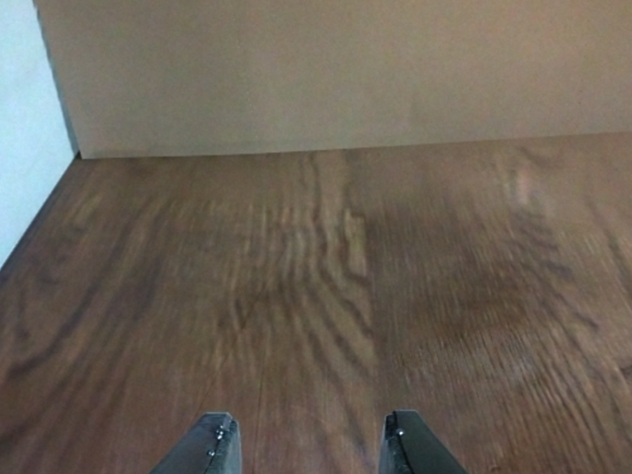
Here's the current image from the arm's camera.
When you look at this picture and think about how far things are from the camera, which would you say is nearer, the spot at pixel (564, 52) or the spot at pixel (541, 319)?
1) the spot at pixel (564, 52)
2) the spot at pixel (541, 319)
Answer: 2) the spot at pixel (541, 319)
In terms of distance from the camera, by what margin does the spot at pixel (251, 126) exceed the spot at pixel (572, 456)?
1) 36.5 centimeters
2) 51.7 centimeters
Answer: 1) 36.5 centimeters
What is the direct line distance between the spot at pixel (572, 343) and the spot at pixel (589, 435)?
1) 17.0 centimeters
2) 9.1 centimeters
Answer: 2) 9.1 centimeters
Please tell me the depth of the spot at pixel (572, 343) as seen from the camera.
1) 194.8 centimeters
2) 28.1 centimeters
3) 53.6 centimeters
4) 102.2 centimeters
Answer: 3) 53.6 centimeters
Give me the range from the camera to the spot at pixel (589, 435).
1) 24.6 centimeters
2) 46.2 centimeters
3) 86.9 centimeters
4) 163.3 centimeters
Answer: 2) 46.2 centimeters
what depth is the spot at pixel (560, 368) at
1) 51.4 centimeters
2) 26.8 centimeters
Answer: 1) 51.4 centimeters
